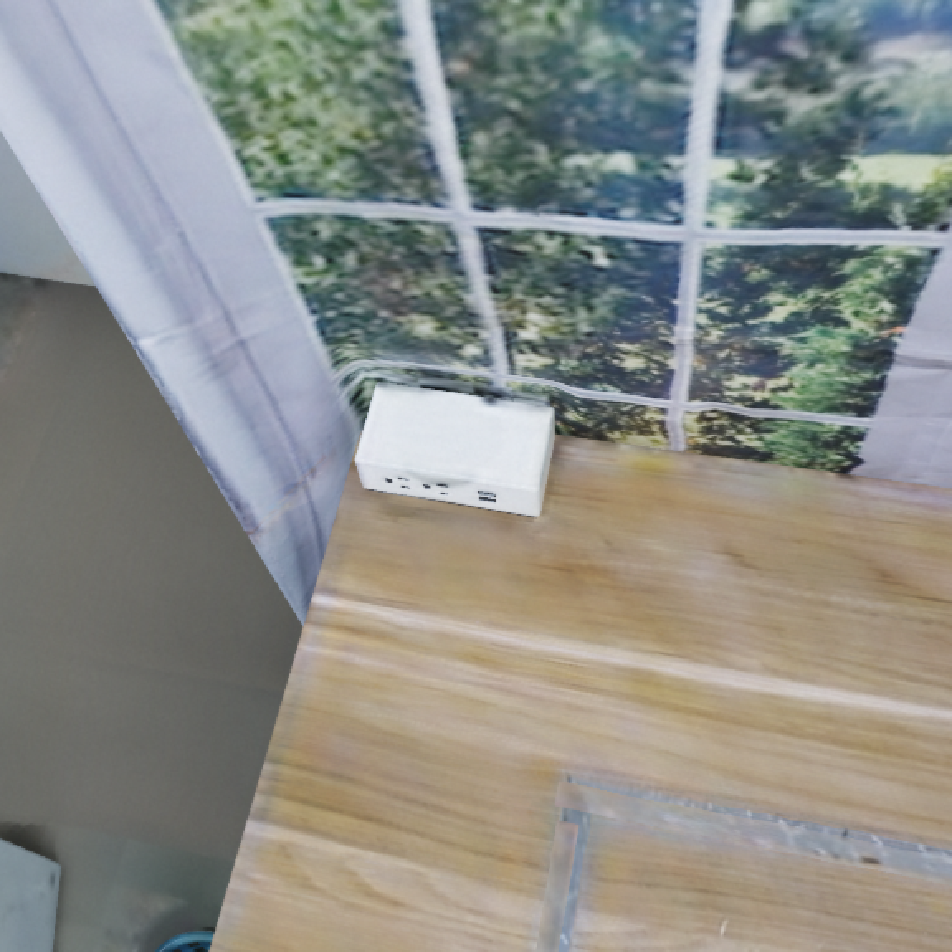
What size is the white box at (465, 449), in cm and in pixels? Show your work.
Physical span ~ 14.4 cm
Edge pixels: (362, 432), (550, 463)
Span in the image = sqrt((550 - 362)**2 + (463 - 432)**2) = 191 px
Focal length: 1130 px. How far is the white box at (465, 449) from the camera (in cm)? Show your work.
Depth = focal length * physical span / span in the image = 1130 * 14.4 / 191 = 85.2 cm
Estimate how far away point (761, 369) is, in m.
0.742
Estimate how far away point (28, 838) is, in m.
1.684
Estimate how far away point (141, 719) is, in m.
1.748
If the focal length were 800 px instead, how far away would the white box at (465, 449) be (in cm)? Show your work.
Depth = focal length * physical span / span in the image = 800 * 14.4 / 191 = 60.3 cm
